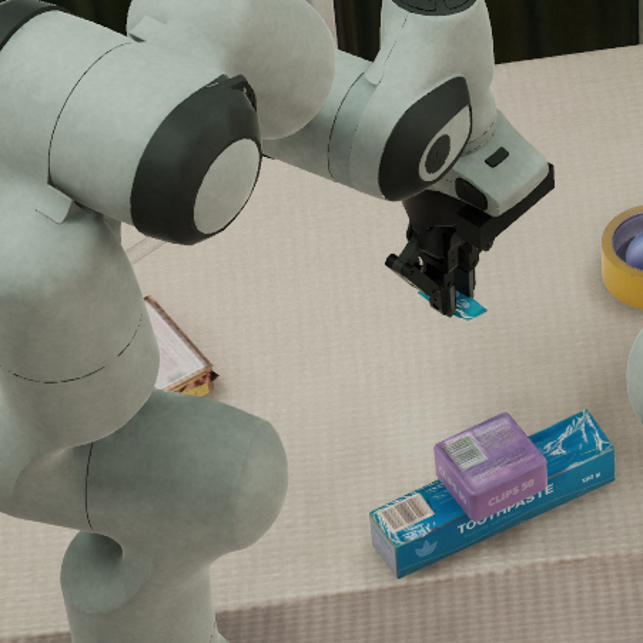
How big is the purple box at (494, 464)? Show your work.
Real span ≈ 8.1 cm
Opposite edges: (446, 488), (534, 445)
Span in pixels = √((534 - 446)² + (488 - 445)²) = 98 px
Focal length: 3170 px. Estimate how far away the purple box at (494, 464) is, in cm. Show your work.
Depth = focal length · real span / span in pixels = 3170 · 8.1 / 98 = 262.0 cm
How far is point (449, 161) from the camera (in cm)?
241.8
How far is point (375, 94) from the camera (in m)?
2.376
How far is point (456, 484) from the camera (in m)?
2.612
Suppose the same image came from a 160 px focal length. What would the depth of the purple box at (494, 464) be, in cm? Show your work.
Depth = focal length · real span / span in pixels = 160 · 8.1 / 98 = 13.2 cm
